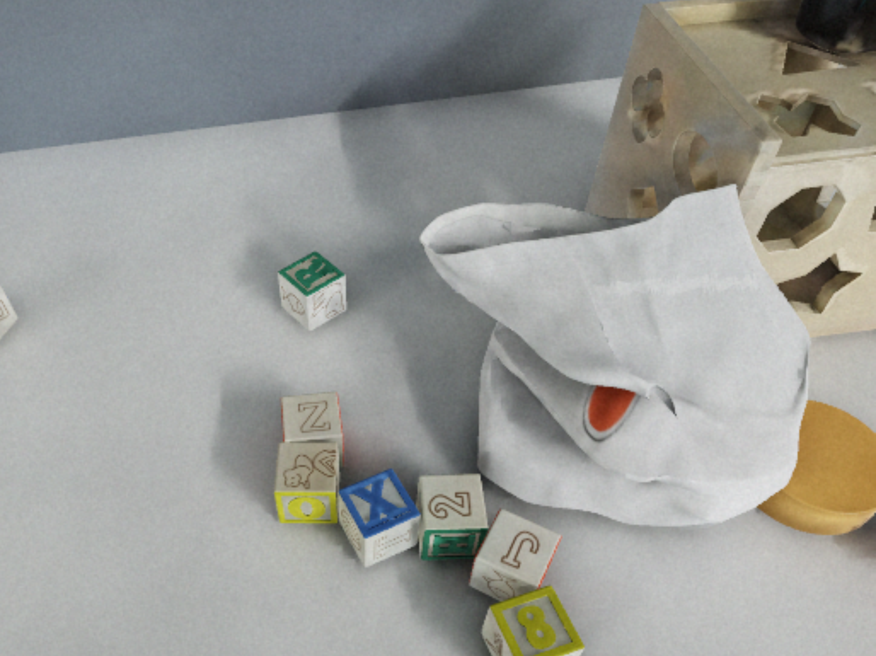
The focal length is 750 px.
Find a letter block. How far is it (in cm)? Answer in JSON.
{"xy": [505, 571], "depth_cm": 33.0}
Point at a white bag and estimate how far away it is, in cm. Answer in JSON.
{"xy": [576, 377], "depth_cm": 33.7}
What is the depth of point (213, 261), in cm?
51.0
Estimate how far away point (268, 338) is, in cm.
46.4
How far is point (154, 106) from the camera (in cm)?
59.0
